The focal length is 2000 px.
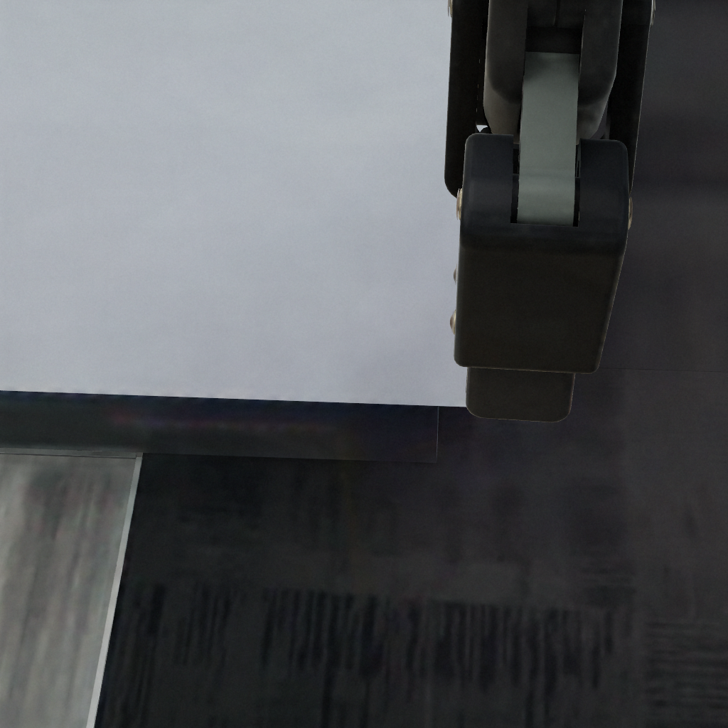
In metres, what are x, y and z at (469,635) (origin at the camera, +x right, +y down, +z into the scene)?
(0.100, 0.257, 1.891)

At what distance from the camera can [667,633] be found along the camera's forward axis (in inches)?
74.43

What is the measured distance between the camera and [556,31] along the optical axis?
1.092ft

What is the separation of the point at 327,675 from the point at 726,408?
1.740 ft

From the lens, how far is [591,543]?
77.42 inches

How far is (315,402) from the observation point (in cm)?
198.5

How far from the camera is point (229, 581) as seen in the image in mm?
1939

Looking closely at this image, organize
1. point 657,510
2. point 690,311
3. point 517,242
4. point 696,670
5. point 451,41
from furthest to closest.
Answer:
point 690,311
point 657,510
point 696,670
point 451,41
point 517,242

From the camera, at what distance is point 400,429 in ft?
6.586

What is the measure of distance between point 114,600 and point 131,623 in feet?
0.101

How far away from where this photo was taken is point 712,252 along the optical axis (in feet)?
7.395

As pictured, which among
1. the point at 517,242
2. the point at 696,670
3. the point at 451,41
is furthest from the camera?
the point at 696,670

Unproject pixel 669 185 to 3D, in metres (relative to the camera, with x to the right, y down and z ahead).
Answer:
(0.357, -0.209, 2.335)

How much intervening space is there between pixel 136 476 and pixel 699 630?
1.914 feet

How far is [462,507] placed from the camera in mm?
2001

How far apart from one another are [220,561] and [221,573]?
1.4 cm

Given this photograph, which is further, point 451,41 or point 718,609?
point 718,609

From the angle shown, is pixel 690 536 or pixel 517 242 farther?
pixel 690 536

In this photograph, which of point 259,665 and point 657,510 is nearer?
point 259,665

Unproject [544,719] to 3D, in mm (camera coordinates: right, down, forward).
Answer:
(165, 324, 1826)

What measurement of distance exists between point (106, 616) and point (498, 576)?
379 millimetres

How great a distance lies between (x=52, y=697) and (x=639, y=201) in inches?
35.96

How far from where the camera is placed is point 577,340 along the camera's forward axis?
0.356 metres
